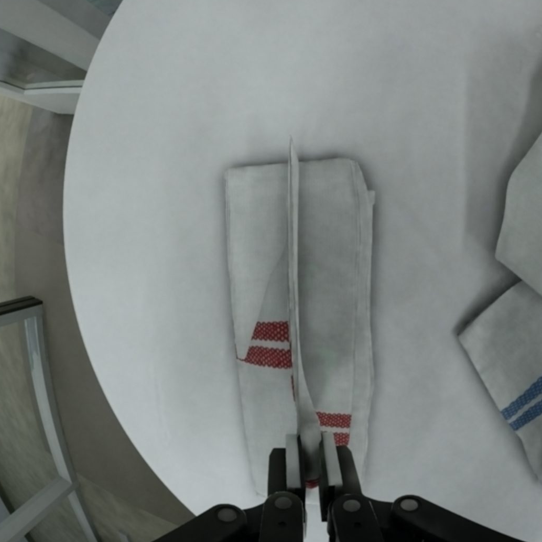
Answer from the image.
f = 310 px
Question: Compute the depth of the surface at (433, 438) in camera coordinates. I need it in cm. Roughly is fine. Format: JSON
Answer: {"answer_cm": 16}

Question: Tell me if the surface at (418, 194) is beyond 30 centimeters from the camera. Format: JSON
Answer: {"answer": false}

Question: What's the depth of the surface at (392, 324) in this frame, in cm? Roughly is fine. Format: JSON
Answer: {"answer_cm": 16}

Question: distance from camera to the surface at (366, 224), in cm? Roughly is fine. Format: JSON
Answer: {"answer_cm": 15}

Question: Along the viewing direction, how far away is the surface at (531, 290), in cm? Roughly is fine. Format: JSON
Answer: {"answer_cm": 12}

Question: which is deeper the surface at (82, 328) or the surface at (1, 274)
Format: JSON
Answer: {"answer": "surface at (1, 274)"}

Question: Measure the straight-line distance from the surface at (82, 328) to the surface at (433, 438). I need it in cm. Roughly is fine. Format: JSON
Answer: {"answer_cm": 26}

